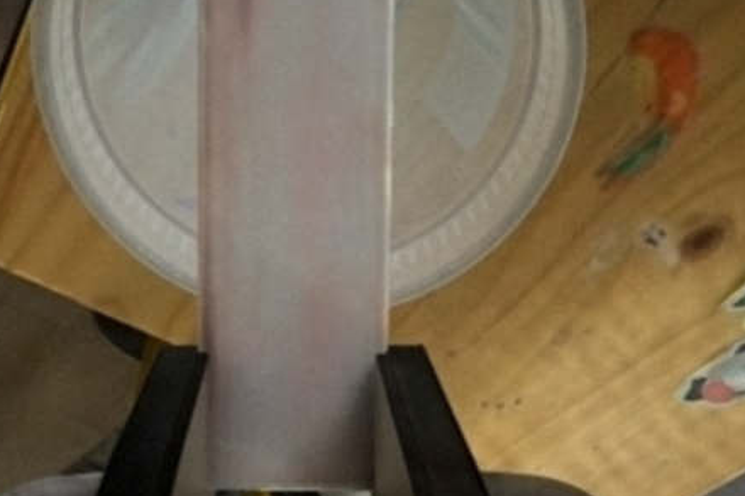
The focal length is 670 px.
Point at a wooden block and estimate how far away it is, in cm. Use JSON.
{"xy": [275, 48], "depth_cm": 8.4}
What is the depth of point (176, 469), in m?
0.06
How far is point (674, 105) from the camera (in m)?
0.28
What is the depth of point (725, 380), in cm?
39.0
